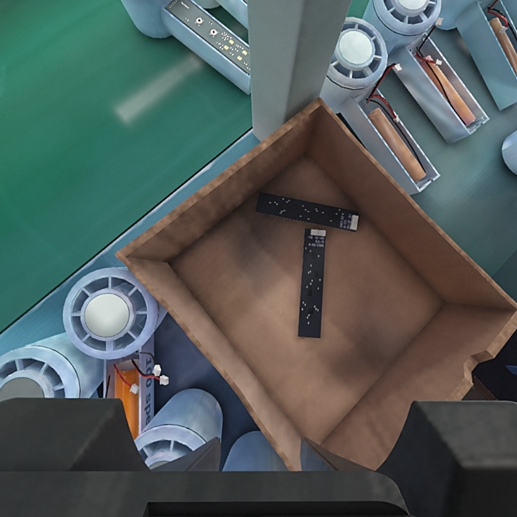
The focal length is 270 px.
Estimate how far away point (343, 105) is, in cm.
24.4
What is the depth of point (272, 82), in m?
0.167
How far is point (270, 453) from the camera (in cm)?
18.9
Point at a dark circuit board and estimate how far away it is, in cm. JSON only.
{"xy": [306, 320], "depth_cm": 23.0}
